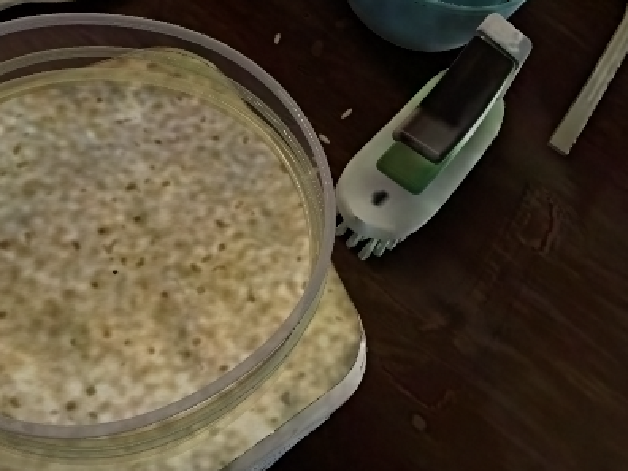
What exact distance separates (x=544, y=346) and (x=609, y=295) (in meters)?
0.043

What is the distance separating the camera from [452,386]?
1.052ft

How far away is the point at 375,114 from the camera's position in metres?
0.363

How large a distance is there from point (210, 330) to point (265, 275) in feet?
0.059

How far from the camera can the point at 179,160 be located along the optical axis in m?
0.201

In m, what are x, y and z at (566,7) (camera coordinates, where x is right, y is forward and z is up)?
(0.130, 0.416, 0.117)

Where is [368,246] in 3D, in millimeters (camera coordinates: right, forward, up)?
(22, 325, -4)

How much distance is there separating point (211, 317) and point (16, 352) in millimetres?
41

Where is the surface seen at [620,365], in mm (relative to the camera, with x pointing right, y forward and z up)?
(132, 341, -56)

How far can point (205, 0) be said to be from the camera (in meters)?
0.366

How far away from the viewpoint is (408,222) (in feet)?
1.020

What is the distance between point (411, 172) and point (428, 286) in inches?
2.70

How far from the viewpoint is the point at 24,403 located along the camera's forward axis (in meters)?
0.172

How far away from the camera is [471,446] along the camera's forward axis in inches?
12.30

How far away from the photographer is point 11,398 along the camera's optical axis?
6.74 inches

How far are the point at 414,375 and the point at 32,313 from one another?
6.95 inches

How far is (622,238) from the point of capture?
0.367 meters

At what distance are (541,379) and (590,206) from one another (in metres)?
0.090
